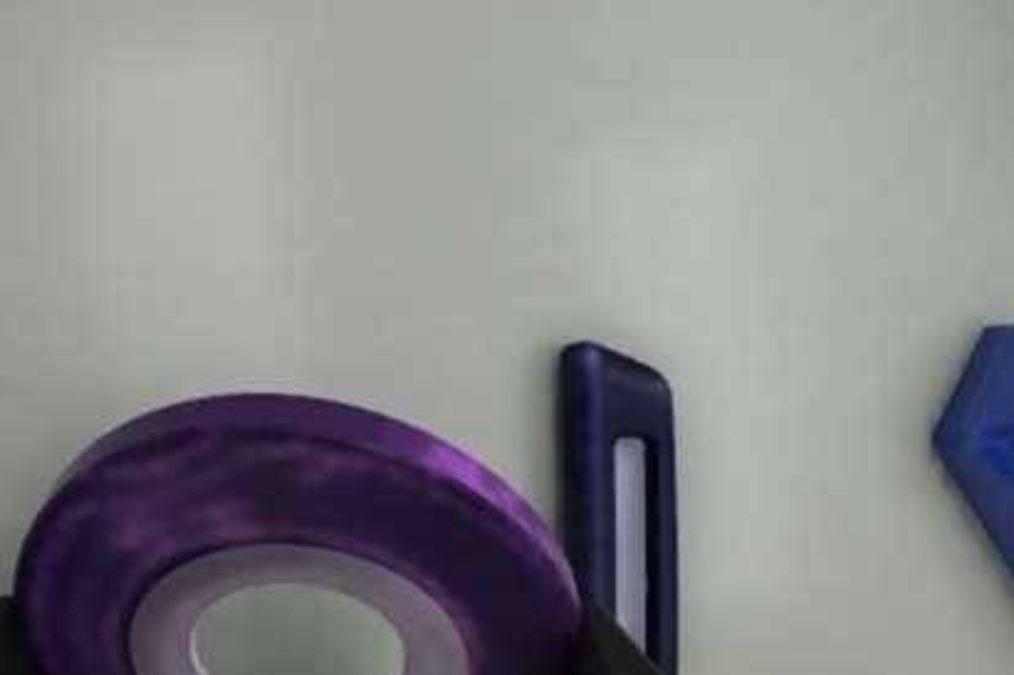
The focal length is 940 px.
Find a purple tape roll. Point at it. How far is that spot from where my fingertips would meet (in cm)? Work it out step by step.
Where the fingertips would meet: pixel (295, 640), depth ≈ 11.3 cm
Purple tape roll: pixel (112, 527), depth ≈ 9.6 cm
Ahead = object depth - fingertip depth = 9.6 - 11.3 = -1.7 cm
Right of the fingertips ≈ -1.8 cm
Down from the fingertips ≈ -1.6 cm
Total distance = √(ahead² + right² + down²) = √((-1.7)² + (-1.8)² + (-1.6)²) = 2.9 cm
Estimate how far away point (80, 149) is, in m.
0.173
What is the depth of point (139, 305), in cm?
17.6
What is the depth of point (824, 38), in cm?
23.6
